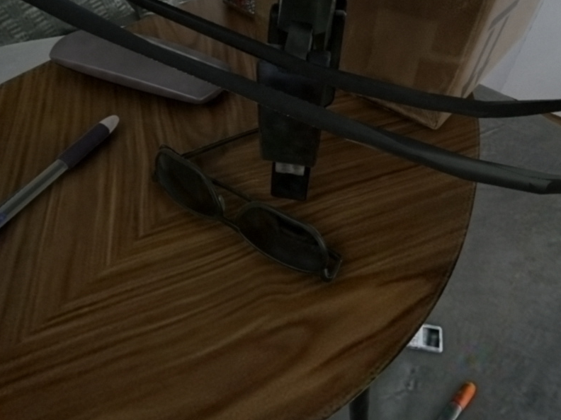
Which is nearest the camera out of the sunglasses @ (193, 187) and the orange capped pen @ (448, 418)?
sunglasses
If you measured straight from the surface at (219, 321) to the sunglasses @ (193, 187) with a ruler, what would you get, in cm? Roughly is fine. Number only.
8
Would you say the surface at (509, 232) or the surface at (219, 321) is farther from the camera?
surface at (509, 232)
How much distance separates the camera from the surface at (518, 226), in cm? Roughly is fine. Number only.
90
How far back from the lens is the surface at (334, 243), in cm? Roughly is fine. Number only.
25
